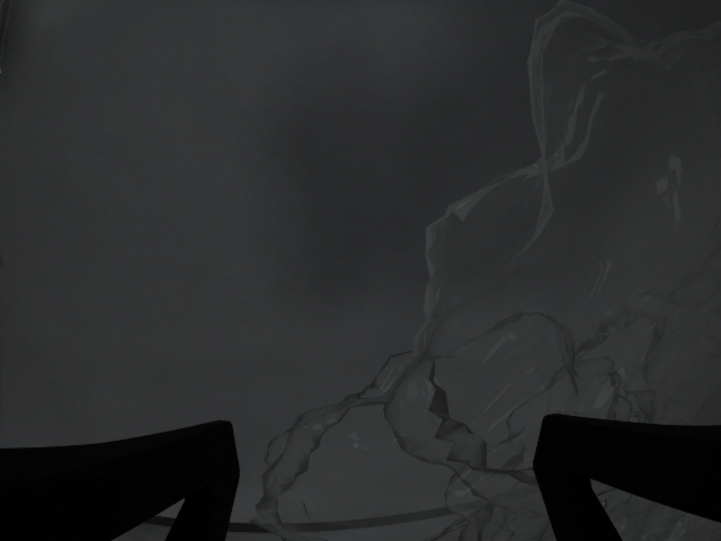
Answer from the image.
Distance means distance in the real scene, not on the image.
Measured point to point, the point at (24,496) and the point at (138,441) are 2.4 cm apart.
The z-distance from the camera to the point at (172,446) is 4.4 cm.
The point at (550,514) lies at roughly 5.7 cm from the camera.
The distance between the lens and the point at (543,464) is 6.4 cm.
